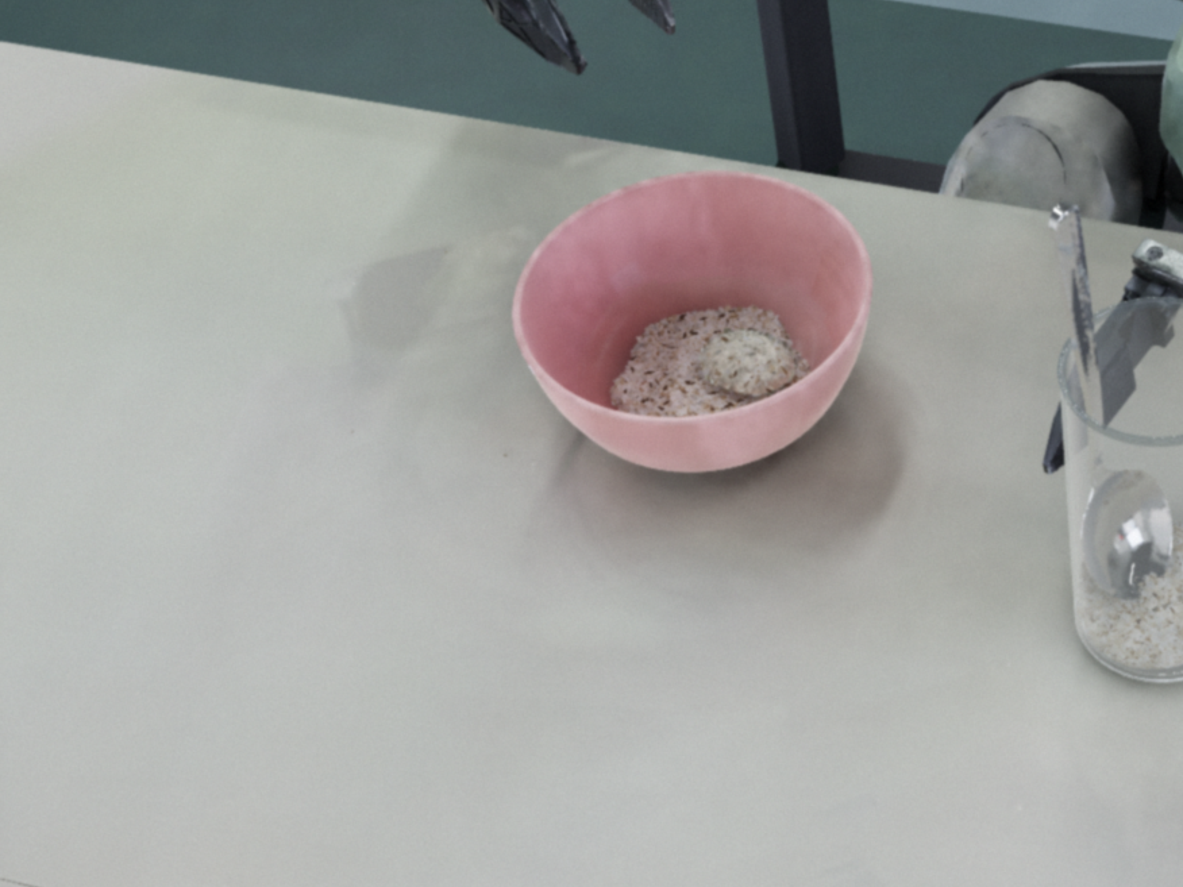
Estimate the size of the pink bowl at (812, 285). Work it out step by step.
Actual span ≈ 13.2 cm
Edges: (513, 321), (866, 321)
Apparent span = 866 − 513 = 353 px
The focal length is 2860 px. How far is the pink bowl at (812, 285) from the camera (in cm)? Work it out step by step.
Distance from the camera = focal length × actual span ÷ apparent span = 2860 × 13.2 ÷ 353 = 106.9 cm
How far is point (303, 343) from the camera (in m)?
1.139
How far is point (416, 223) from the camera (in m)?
1.184
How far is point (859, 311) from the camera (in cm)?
104.3
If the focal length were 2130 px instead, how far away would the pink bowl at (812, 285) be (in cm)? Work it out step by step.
Distance from the camera = focal length × actual span ÷ apparent span = 2130 × 13.2 ÷ 353 = 79.6 cm
